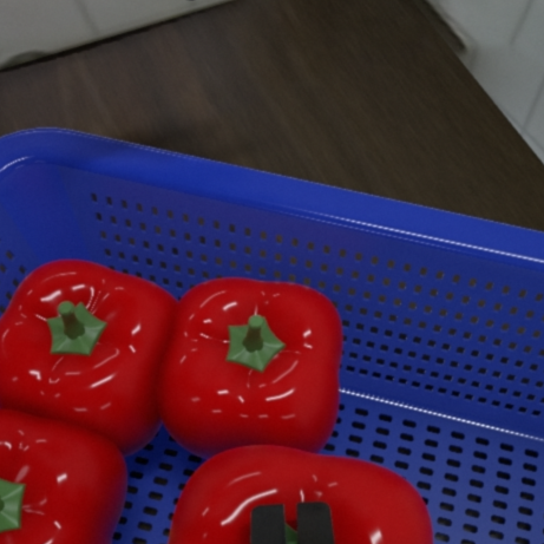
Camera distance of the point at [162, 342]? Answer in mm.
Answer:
about 279 millimetres
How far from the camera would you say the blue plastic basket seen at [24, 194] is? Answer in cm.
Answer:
about 31.1 centimetres
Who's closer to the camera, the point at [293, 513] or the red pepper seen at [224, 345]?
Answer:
the point at [293, 513]
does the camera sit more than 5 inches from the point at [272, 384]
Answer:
yes
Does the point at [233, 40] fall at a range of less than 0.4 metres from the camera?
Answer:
no
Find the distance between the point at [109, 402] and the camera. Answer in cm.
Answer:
about 26.3 centimetres
